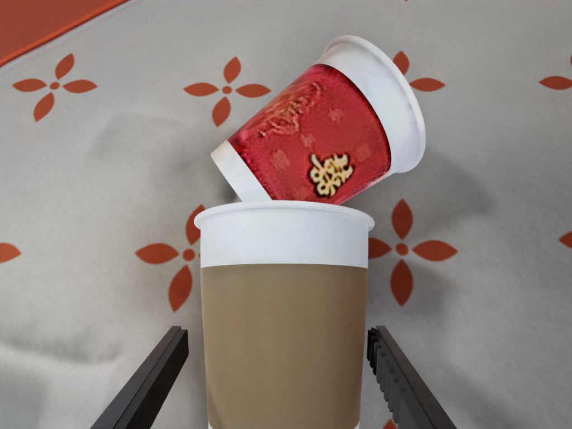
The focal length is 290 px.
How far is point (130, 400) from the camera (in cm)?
7.8
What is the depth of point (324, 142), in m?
0.113
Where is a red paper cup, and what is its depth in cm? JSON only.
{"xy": [372, 104], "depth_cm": 11.3}
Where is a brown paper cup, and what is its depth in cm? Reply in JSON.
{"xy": [272, 314], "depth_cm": 8.8}
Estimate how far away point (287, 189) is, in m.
0.116
